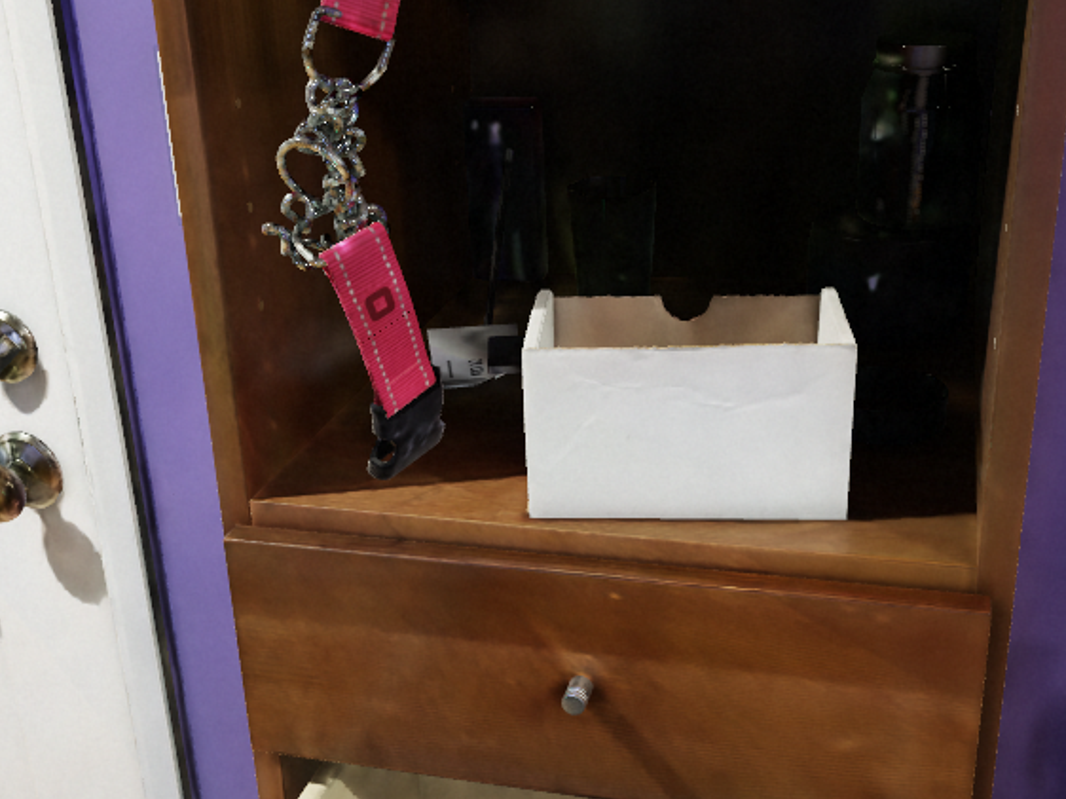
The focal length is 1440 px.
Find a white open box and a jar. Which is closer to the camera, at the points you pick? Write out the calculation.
White open box: at (621, 380), depth: about 63.1 cm
Jar: at (905, 103), depth: about 81.0 cm
Depths: 63.1 < 81.0
Answer: white open box
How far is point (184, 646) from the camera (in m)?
1.269
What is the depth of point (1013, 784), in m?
1.097
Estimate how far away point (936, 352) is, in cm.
83.6
